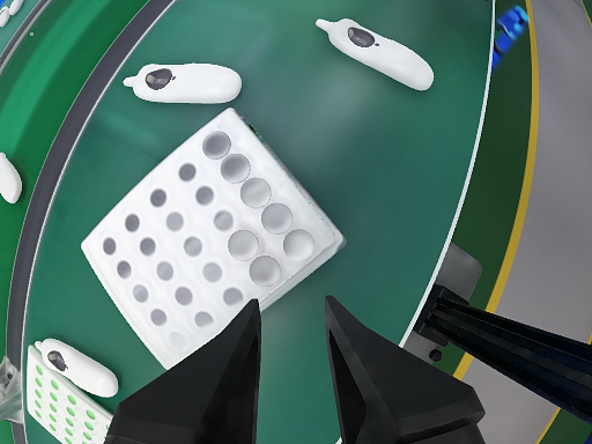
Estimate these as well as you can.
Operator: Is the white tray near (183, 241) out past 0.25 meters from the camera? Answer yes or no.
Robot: No
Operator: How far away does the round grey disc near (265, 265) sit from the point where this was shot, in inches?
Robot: The round grey disc near (265, 265) sits about 6.6 inches away.
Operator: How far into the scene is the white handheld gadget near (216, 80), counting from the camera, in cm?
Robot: Roughly 19.0 centimeters.
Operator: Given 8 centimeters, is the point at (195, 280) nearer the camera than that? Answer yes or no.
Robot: No
